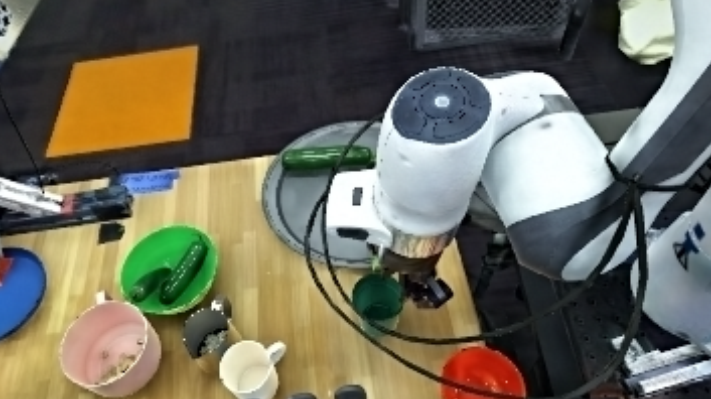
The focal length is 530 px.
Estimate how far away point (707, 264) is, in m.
0.586
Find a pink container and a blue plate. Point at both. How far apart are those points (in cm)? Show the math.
Pink container: pixel (125, 323), depth ≈ 84.9 cm
Blue plate: pixel (3, 317), depth ≈ 89.9 cm
Difference across the image ≈ 22.5 cm
Depth difference = 89.9 − 84.9 = 5.0 cm
Straight-line distance = √(difference across the image² + depth difference²) = √(22.5² + 5.0²) = 23.0 cm
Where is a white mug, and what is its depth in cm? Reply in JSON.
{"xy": [258, 373], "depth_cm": 79.6}
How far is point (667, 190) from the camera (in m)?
0.344
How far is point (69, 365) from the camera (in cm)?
76.6
